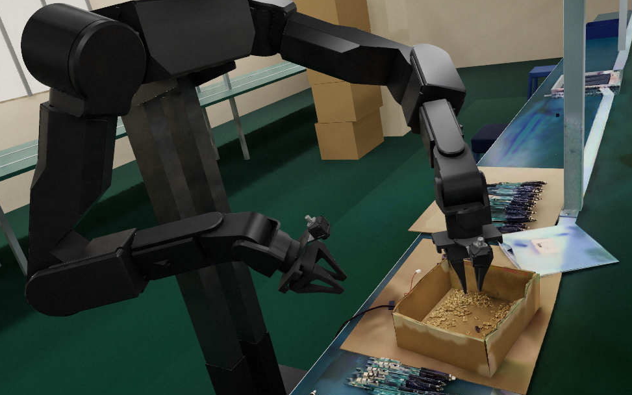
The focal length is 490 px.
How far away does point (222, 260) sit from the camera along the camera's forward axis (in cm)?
80.6

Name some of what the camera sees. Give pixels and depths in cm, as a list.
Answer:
- cardboard sheet (373, 344): 85.4 cm
- cardboard box (412, 330): 78.8 cm
- grey metal post (573, 118): 108.7 cm
- bag (542, 245): 101.6 cm

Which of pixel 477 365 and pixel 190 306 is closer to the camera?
pixel 477 365

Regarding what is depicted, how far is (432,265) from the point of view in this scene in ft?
3.477

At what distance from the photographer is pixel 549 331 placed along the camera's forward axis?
0.798m

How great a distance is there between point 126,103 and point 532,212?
0.913 metres

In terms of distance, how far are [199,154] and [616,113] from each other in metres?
1.633

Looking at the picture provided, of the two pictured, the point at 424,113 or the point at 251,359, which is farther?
the point at 251,359

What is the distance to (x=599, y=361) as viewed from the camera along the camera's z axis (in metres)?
0.714

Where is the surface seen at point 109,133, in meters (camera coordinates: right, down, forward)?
(-0.305, -0.094, 0.742)

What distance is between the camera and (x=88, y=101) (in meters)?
0.674

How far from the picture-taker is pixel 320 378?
80.5cm

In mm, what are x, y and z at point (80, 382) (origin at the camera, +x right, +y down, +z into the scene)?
(-1023, 808, 2156)

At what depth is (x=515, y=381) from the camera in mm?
704

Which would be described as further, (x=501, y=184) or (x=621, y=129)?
(x=621, y=129)

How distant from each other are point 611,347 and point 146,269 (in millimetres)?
749

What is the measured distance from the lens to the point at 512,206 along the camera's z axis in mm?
1168

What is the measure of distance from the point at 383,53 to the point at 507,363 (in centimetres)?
61.5
